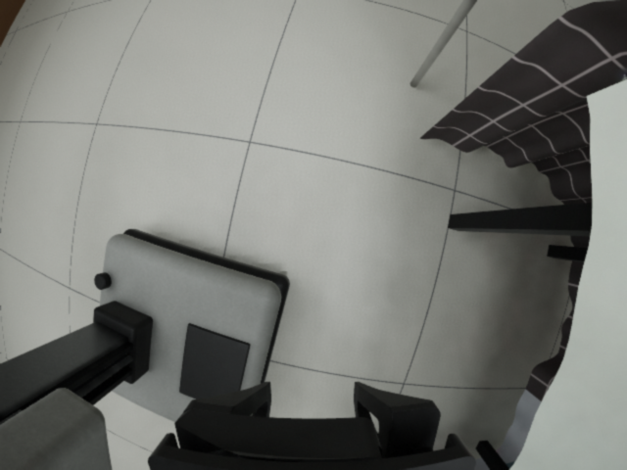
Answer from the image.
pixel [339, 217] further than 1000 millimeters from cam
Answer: no
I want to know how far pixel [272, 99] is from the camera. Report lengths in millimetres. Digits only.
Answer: 774
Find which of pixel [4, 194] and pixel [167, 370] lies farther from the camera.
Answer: pixel [4, 194]
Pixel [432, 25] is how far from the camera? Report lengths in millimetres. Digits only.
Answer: 758
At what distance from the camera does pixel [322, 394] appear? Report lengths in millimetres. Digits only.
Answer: 796
